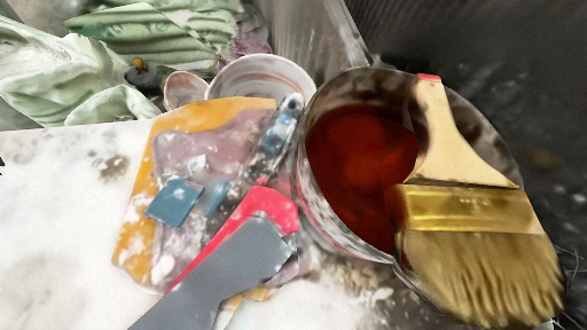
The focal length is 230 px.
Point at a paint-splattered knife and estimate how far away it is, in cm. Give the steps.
Position in the image: (283, 119)
Edges: (243, 167), (268, 181)
Apparent span = √((268 − 243)² + (181 − 167)²) = 29 px
Real span ≈ 2.7 cm
Depth = focal length × real span ÷ apparent span = 230 × 2.7 ÷ 29 = 21.4 cm
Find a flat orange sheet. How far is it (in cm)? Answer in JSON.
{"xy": [147, 250], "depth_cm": 18.6}
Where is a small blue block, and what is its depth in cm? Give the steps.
Position in the image: (178, 206)
Edges: (159, 191), (190, 212)
Apparent span = √((190 − 159)² + (212 − 191)²) = 37 px
Real span ≈ 3.2 cm
Depth = focal length × real span ÷ apparent span = 230 × 3.2 ÷ 37 = 19.9 cm
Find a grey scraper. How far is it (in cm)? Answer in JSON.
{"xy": [211, 280], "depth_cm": 17.5}
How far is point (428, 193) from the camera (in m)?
0.147
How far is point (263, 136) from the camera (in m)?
0.224
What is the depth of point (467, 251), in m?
0.137
